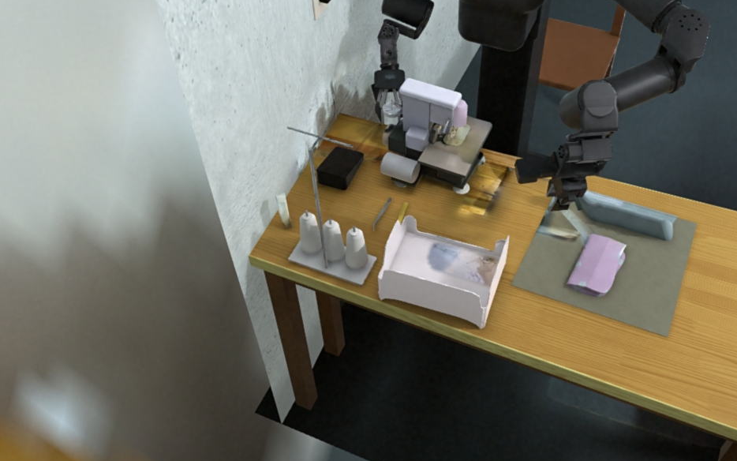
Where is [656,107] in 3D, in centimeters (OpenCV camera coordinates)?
(120.7, -51.5, 329.1)

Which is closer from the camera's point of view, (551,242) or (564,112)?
(564,112)

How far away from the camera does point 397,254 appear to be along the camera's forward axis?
1.81 meters

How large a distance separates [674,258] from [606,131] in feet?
1.53

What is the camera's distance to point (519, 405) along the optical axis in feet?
8.07

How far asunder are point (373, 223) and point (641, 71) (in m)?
0.71

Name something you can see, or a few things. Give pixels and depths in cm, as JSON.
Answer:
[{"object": "grey sewing mat", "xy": [640, 294], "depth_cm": 174.6}, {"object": "black block", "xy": [334, 176], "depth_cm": 195.4}, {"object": "white tray", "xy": [470, 298], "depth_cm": 163.7}, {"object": "thread stand", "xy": [301, 257], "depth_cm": 184.6}, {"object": "thread cones", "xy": [355, 260], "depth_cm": 178.7}, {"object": "overlocker machine", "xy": [417, 133], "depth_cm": 190.8}]

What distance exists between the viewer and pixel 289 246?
1879 mm

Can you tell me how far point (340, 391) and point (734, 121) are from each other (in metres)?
1.99

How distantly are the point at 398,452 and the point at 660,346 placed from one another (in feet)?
3.23

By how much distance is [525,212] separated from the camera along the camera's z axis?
191.5 centimetres

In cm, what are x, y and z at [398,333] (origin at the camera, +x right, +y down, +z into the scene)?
(10.0, 34.6, 264.5)

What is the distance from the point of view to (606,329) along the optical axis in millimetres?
1696

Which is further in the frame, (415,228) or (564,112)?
(415,228)

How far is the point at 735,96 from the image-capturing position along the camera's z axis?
3.31 metres

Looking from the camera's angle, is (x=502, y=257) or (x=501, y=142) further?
(x=501, y=142)

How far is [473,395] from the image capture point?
248.7 centimetres

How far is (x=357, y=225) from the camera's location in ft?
6.27
